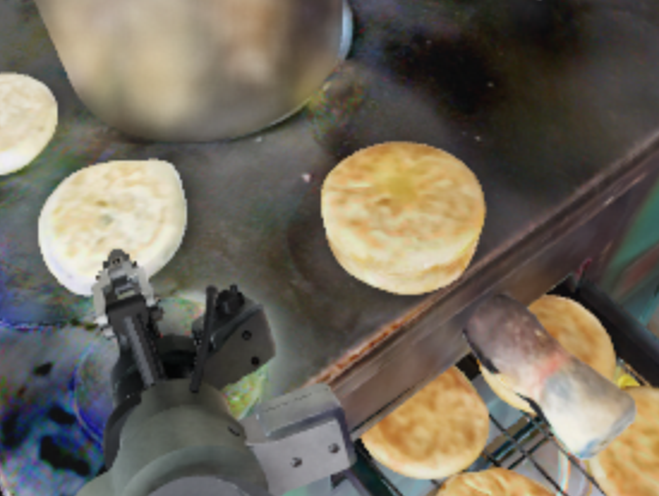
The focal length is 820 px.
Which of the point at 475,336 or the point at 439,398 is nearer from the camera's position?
the point at 475,336

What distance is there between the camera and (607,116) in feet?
2.333

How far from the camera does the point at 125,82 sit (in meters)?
0.649

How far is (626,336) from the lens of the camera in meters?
0.841

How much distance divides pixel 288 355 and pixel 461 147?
0.236m

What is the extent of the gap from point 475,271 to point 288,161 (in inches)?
7.09

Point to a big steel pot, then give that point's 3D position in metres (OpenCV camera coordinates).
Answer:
(185, 15), at (-0.105, -0.170, 0.582)

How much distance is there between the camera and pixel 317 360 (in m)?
0.597

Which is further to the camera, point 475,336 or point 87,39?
point 475,336

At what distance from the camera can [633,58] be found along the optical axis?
0.746 m

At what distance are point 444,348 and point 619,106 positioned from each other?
252mm

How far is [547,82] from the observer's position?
28.91 inches

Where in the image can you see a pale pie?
[70, 250]

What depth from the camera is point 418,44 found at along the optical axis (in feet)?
2.516

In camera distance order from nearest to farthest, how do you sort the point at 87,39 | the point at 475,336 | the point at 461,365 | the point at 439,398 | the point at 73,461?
the point at 73,461 < the point at 87,39 < the point at 475,336 < the point at 439,398 < the point at 461,365

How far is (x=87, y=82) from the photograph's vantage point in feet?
2.232

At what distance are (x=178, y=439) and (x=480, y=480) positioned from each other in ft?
1.394

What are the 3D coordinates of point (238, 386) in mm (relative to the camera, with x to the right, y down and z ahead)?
(-65, 98, 587)

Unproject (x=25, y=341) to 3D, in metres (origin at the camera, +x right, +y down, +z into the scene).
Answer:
(-0.231, 0.071, 0.610)

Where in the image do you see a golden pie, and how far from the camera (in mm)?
(413, 221), 603 mm
